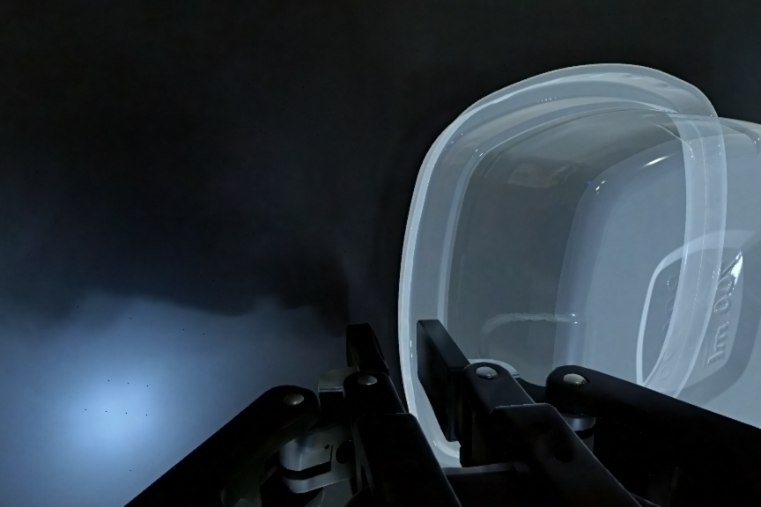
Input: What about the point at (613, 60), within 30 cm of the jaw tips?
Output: yes
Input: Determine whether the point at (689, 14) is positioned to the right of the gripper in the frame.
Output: yes
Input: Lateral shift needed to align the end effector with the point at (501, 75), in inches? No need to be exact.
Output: Looks like 2 in right.
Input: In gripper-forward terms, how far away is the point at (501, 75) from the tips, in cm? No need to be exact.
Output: Roughly 4 cm.
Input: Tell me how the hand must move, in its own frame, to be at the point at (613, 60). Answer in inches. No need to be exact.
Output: The gripper should go 4 in right, 4 in up and 2 in forward.
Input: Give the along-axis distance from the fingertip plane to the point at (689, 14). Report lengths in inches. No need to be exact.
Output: The point at (689, 14) is 3 in ahead.
